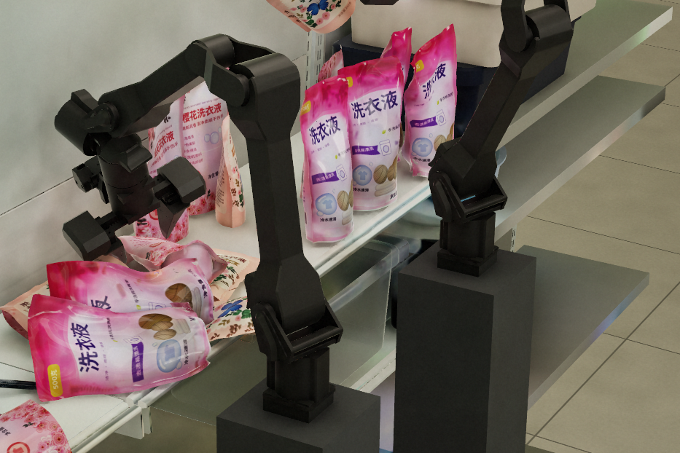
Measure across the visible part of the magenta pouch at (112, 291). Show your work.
True size ≈ 20.3 cm
Edge pixels: (49, 291), (211, 291)
Apparent size = 211 - 49 = 162 px
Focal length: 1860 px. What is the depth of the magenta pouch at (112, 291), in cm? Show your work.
Distance from the camera = focal length · true size / apparent size = 1860 · 20.3 / 162 = 233.1 cm
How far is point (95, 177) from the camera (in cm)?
236.5
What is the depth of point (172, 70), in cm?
214.7
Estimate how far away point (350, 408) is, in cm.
216.1
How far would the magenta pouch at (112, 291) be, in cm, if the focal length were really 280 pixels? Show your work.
Distance from the camera = focal length · true size / apparent size = 280 · 20.3 / 162 = 35.1 cm
